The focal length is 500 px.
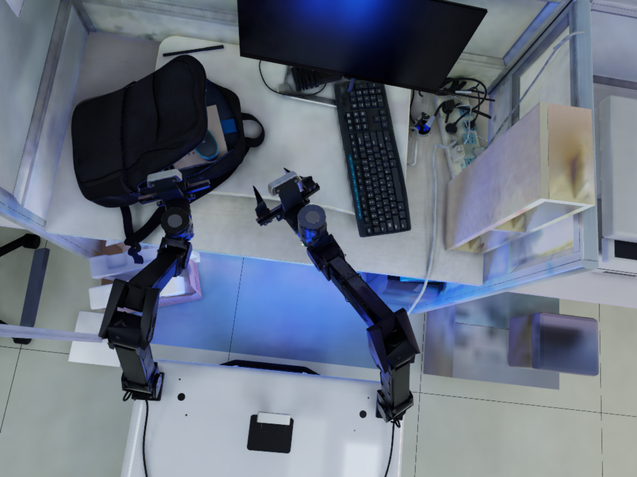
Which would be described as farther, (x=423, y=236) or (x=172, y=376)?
(x=423, y=236)

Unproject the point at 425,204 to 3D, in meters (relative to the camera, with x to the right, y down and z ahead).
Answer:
(0.312, -0.101, 1.470)

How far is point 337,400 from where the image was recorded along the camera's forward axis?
1312 mm

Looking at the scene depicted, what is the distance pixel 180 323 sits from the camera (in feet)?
6.702

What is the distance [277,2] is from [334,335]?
135.3 cm

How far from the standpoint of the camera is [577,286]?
1.466 metres

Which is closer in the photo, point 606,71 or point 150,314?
point 150,314

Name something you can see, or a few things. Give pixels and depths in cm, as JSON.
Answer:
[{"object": "small wooden desk shelf", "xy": [556, 184], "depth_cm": 96.5}, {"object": "black keyboard", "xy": [375, 133], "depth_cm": 140.3}]

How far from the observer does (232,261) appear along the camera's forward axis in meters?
2.122

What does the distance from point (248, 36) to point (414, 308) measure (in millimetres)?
1278

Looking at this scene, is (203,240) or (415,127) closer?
(203,240)

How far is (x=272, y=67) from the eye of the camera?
1.446 m

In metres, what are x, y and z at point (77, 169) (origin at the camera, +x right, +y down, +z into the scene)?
(-0.619, -0.178, 1.291)

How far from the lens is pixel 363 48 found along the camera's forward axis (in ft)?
4.098

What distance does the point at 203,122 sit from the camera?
1177 millimetres

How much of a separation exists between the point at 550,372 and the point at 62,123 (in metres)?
1.794

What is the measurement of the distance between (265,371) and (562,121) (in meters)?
0.911

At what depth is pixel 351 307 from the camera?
2135mm
